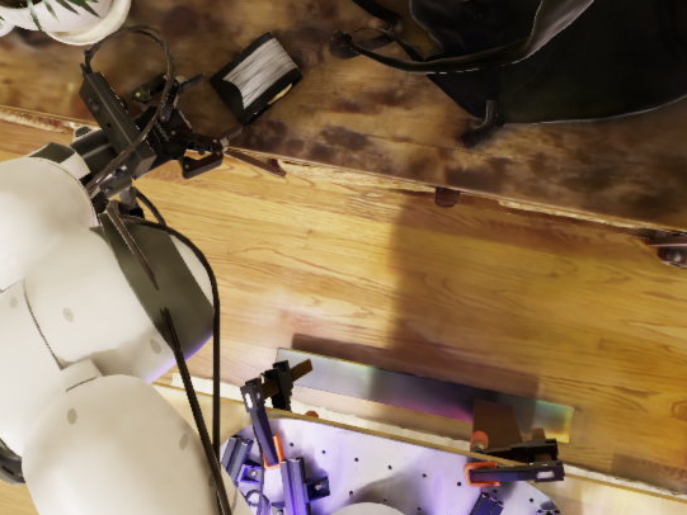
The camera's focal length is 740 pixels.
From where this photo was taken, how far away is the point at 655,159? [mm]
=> Seen from the camera, the point at 655,159 lies at a depth of 985 mm.
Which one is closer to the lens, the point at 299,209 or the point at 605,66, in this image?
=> Comparing the point at 299,209 and the point at 605,66, the smaller distance from the camera belongs to the point at 605,66.
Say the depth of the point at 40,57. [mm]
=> The depth of the point at 40,57 is 1126 mm.
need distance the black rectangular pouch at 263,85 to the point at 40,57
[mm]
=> Between the black rectangular pouch at 263,85 and the point at 40,57, the distance is 379 mm.
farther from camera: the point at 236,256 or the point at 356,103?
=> As for the point at 236,256 and the point at 356,103, the farther away is the point at 236,256.
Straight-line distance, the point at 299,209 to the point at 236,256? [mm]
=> The point at 299,209 and the point at 236,256 sit about 199 mm from each other.
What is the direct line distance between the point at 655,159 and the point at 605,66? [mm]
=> The actual distance between the point at 655,159 and the point at 605,66 is close to 143 mm.
